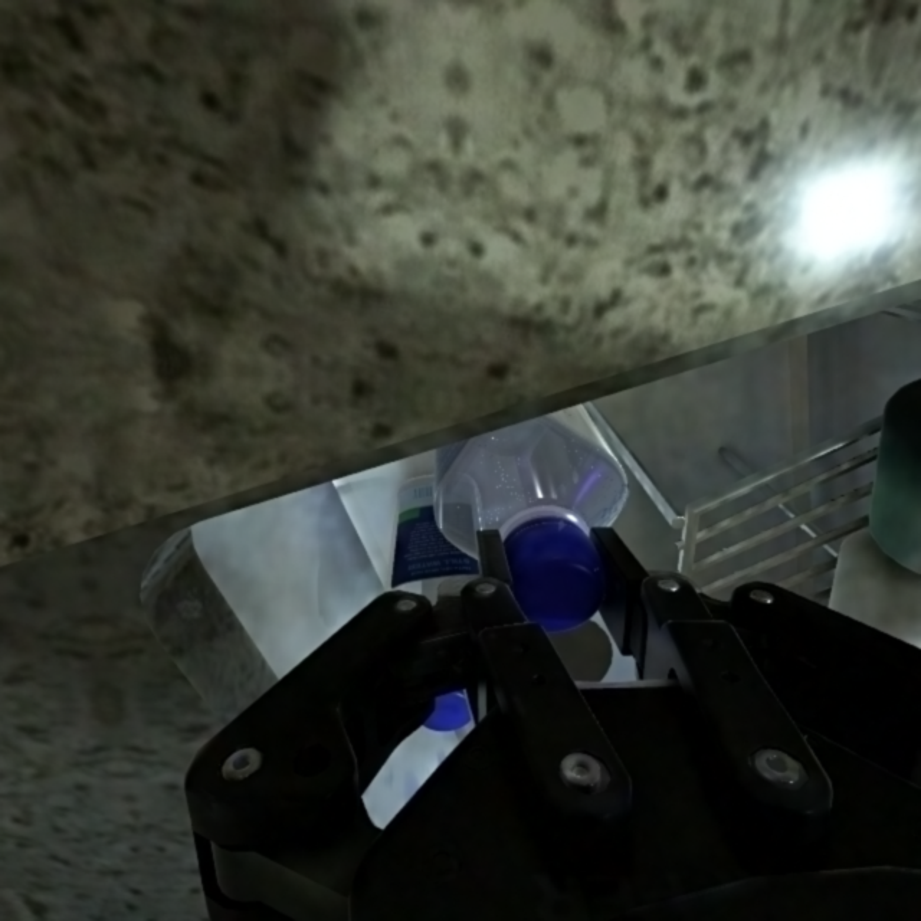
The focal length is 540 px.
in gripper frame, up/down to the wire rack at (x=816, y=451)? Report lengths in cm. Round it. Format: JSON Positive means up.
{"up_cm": 3}
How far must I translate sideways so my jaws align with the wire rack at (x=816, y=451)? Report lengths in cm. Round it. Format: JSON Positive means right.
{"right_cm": 10}
